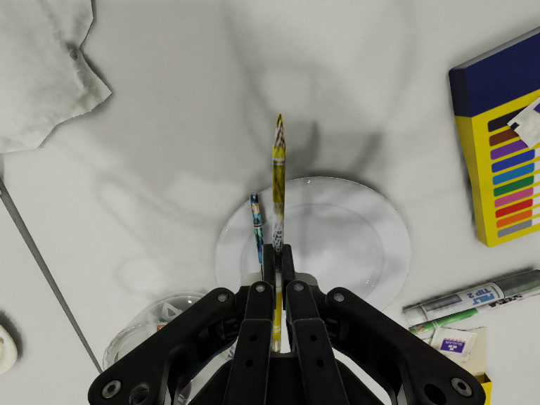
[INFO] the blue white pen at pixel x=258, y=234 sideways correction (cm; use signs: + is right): -1.5
